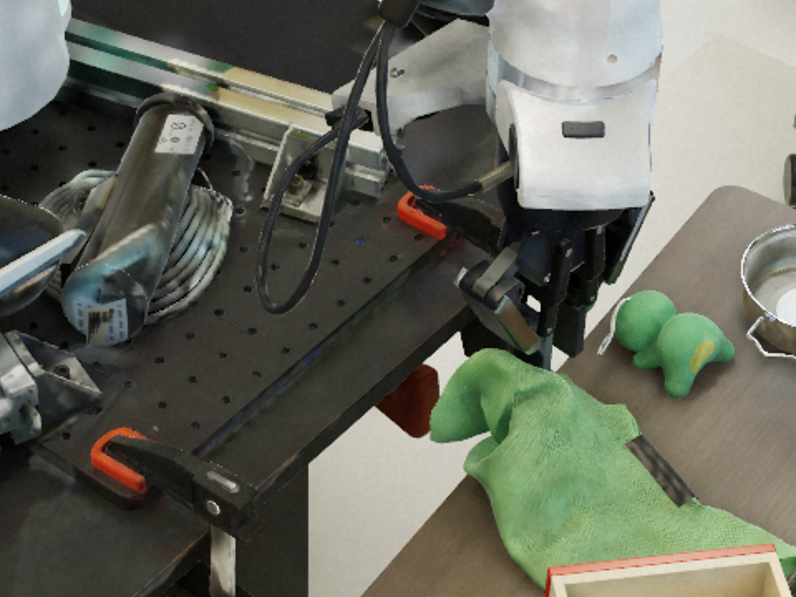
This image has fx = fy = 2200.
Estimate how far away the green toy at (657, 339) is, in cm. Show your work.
Physical size ≈ 6.1 cm
Edge pixels: (612, 313), (702, 365)
Size in the image = sqrt((702 - 612)^2 + (365 - 313)^2) = 104 px
Depth = focal length * physical size / size in the image = 2200 * 6.1 / 104 = 129.0 cm
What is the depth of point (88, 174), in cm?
136.9
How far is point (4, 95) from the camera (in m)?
1.32
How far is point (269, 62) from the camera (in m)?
1.50
